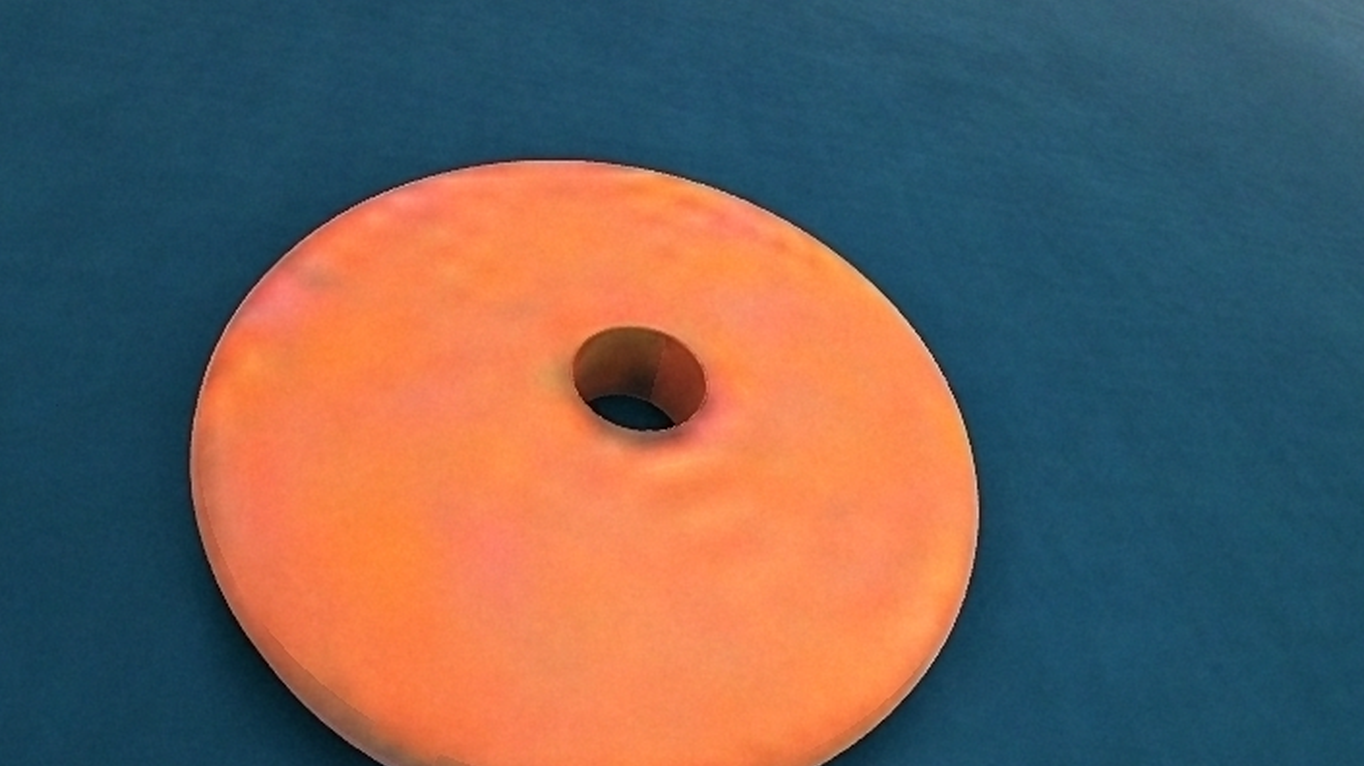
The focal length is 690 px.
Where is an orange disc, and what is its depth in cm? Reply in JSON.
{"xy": [546, 587], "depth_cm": 6.2}
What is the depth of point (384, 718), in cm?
5.3
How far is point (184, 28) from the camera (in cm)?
11.9
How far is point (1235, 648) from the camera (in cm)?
9.6
